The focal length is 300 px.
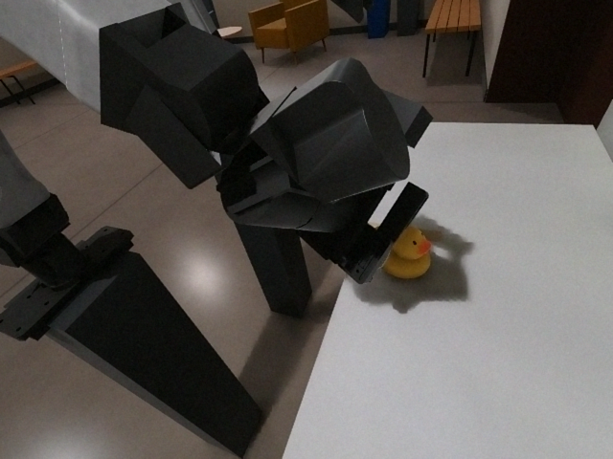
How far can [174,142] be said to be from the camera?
165mm

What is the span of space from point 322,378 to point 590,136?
71.3 cm

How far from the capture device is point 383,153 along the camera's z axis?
0.150m

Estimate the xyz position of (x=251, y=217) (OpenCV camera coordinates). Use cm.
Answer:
(-3.6, -0.8, 19.8)

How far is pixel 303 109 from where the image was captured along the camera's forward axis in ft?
0.503

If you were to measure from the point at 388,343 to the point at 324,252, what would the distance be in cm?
16.3

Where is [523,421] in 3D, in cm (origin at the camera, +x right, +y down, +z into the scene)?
(21.1, 18.7, 29.6)

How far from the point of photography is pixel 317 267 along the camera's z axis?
4.779 ft

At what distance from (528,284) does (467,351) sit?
13.5 cm

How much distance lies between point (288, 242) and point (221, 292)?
57.9 cm

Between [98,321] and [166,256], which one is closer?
[98,321]

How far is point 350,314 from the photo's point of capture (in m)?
0.408

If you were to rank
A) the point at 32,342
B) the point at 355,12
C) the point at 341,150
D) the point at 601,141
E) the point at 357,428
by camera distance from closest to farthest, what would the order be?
the point at 341,150, the point at 357,428, the point at 355,12, the point at 601,141, the point at 32,342

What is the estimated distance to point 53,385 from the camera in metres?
1.217

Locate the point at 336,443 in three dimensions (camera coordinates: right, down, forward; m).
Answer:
(0.030, 0.215, 0.306)

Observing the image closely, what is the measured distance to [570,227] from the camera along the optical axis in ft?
1.503

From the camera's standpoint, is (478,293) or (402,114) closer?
(402,114)

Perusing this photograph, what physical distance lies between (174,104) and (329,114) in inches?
3.11

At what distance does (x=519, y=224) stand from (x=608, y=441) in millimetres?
290

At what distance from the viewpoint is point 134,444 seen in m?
1.021

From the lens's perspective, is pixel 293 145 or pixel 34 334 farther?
pixel 34 334

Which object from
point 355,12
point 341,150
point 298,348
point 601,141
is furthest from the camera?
point 298,348

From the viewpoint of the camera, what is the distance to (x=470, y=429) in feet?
0.976
